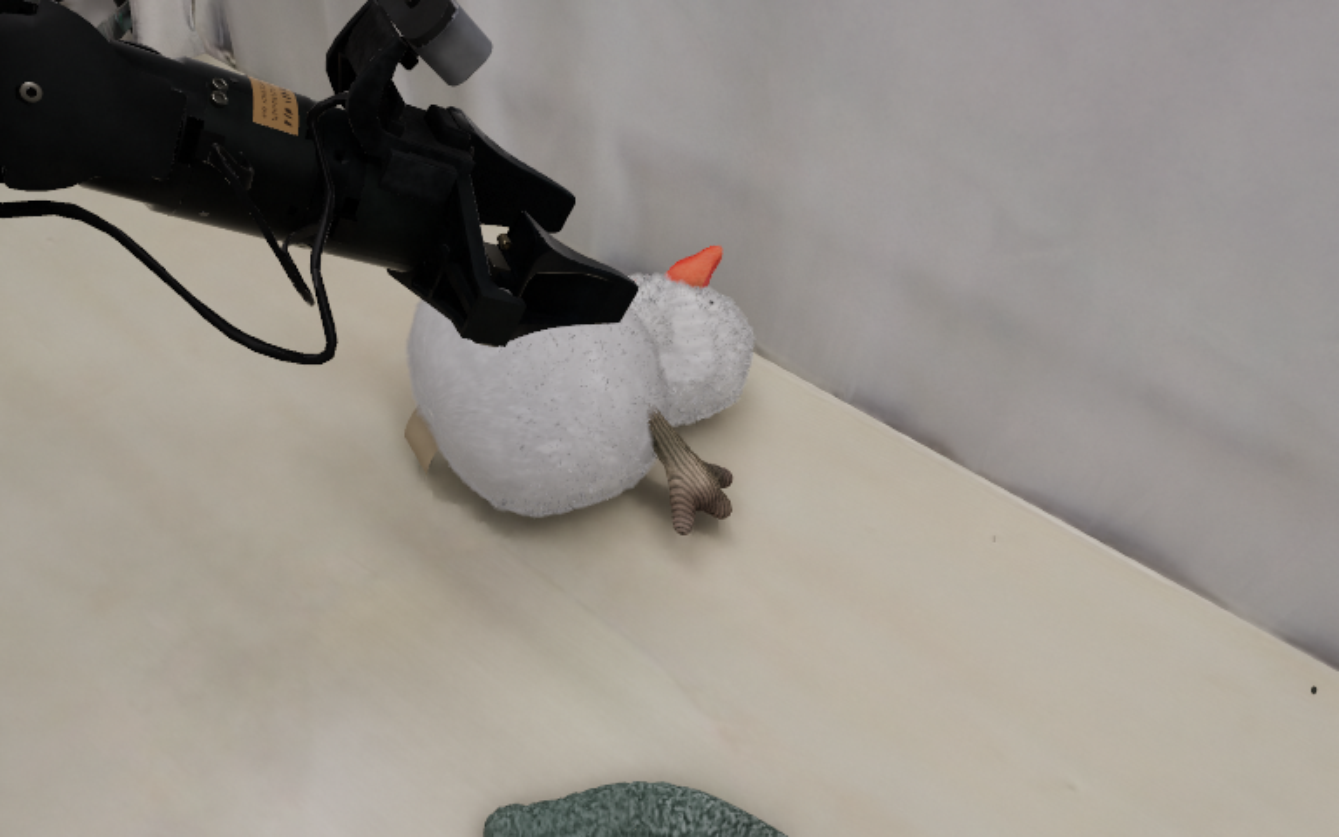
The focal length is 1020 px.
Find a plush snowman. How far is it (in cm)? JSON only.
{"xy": [534, 401], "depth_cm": 53.0}
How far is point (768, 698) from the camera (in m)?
0.541
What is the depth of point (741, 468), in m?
0.645
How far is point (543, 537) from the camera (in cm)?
59.6
